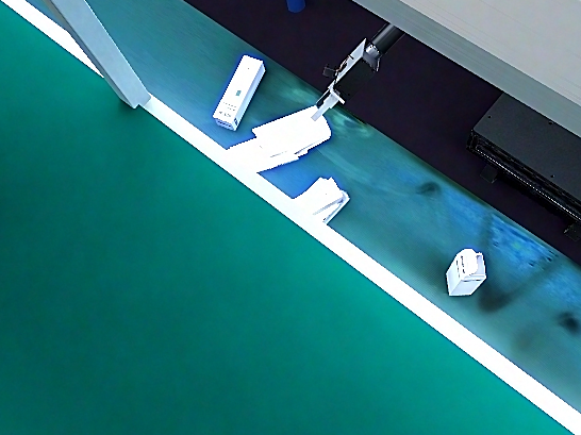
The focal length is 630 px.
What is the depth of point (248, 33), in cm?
245.1
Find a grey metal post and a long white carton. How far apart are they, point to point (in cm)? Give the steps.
Grey metal post: pixel (84, 28), depth: about 86.8 cm
Long white carton: pixel (236, 106), depth: about 149.7 cm
Gap across the image: about 18.8 cm
Depth gap = 149.7 - 86.8 = 62.9 cm
Total distance = sqrt(gap across the image^2 + depth gap^2) = sqrt(18.8^2 + 62.9^2) = 65.6 cm
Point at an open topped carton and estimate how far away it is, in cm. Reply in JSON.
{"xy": [470, 268], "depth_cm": 113.8}
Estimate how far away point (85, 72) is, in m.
1.121
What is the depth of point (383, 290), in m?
0.932
